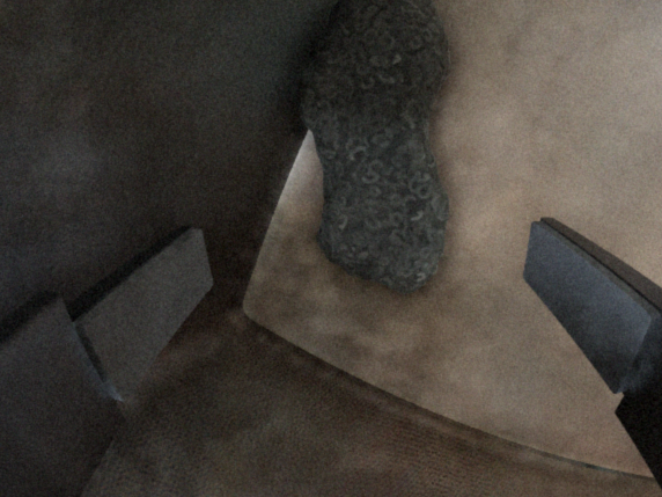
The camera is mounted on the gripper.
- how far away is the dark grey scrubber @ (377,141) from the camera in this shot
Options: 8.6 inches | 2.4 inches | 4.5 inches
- 4.5 inches
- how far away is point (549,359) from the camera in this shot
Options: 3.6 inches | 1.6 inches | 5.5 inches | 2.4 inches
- 5.5 inches
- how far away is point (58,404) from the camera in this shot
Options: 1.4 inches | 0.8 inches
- 1.4 inches
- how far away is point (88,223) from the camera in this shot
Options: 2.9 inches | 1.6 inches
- 2.9 inches
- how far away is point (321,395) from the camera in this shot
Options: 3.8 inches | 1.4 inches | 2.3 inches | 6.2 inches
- 6.2 inches
